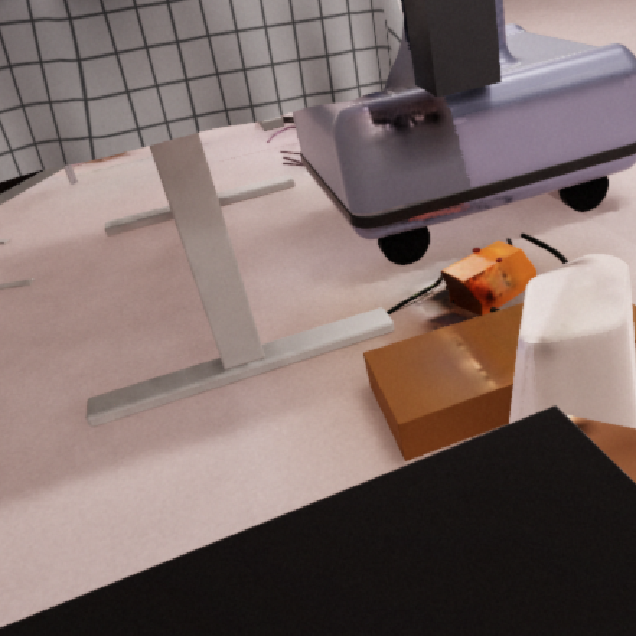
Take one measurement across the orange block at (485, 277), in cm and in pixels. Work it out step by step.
Actual size ≈ 18.8 cm
Opposite edges: (449, 302), (524, 252)
Size in the image = √((524 - 449)² + (302 - 252)²) = 90 px
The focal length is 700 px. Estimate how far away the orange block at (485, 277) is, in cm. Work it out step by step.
Depth = focal length · actual size / size in the image = 700 · 18.8 / 90 = 146.2 cm
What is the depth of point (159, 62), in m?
0.875
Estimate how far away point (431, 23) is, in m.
1.327
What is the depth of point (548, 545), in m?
0.415
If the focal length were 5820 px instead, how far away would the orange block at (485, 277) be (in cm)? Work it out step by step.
Depth = focal length · actual size / size in the image = 5820 · 18.8 / 90 = 1215.7 cm
